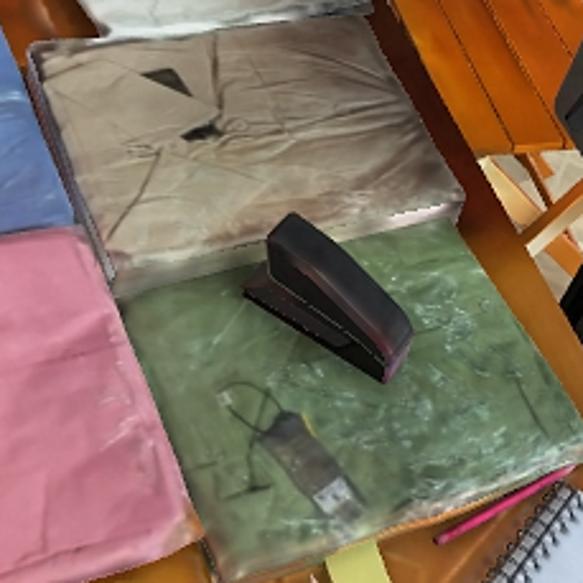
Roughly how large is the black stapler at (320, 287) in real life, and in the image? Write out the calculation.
Real span ≈ 12.2 cm
Edge pixels: (267, 253), (409, 343)
Span in pixels = √((409 - 267)² + (343 - 253)²) = 168 px
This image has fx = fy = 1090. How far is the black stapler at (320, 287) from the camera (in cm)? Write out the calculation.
Distance = focal length · real span / span in pixels = 1090 · 12.2 / 168 = 79.2 cm
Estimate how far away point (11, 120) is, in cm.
85.7
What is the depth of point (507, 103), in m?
1.542
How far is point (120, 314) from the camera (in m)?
0.790
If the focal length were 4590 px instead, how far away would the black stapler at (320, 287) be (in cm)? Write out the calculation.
Distance = focal length · real span / span in pixels = 4590 · 12.2 / 168 = 333.3 cm
